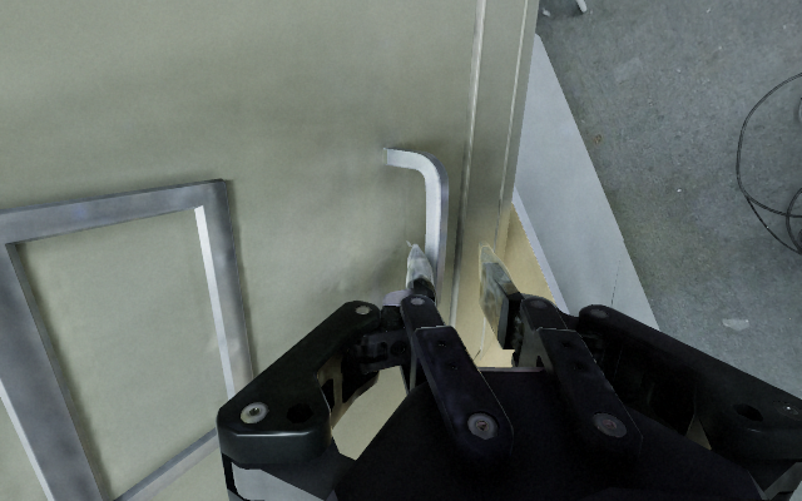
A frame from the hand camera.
What is the Euclidean distance from the gripper fingertips to pixel (401, 28)?
Options: 4 inches | 6 inches | 10 inches
4 inches
From the tips of the fingers, how far is it to pixel (479, 163)?
Options: 3 inches | 4 inches
4 inches
In the gripper frame, how far must I translate up or down so I'm aligned with pixel (404, 277)?
Options: up 1 inch | down 1 inch
down 1 inch
Range to pixel (404, 277)?
Options: 17 inches | 9 inches | 4 inches | 36 inches
9 inches
am i left of pixel (404, 277)
Options: Yes | No
No
